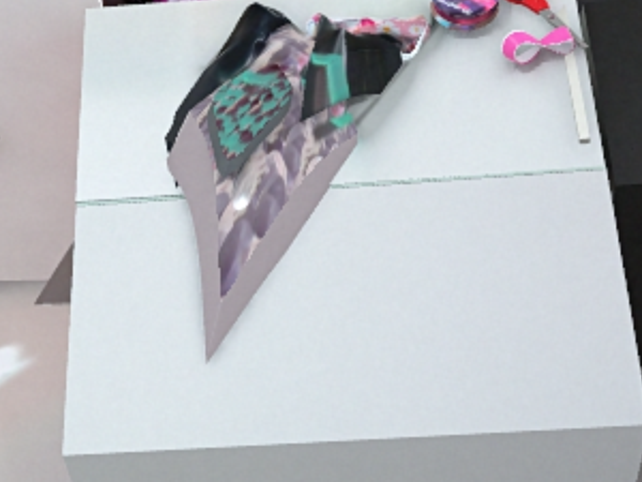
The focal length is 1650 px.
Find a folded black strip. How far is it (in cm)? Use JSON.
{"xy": [341, 58], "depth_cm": 263.4}
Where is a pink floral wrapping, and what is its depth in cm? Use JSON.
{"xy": [414, 33], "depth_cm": 269.1}
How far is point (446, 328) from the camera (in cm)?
237.5
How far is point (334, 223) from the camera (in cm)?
250.4
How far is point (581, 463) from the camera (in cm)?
234.0
